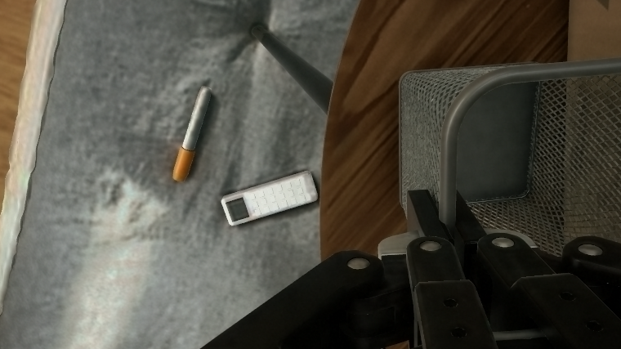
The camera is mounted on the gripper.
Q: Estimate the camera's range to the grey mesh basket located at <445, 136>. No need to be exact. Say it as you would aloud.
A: Thirteen centimetres
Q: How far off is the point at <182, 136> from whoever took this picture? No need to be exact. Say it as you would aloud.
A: Seventy-five centimetres
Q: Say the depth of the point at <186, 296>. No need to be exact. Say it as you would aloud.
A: Eighty-four centimetres
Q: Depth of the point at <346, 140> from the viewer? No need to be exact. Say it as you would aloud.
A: Twenty-seven centimetres
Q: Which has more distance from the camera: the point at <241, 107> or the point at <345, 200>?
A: The point at <241, 107>
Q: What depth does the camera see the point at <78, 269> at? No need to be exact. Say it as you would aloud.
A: Eighty-one centimetres
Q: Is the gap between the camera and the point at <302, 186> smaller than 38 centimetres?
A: Nope
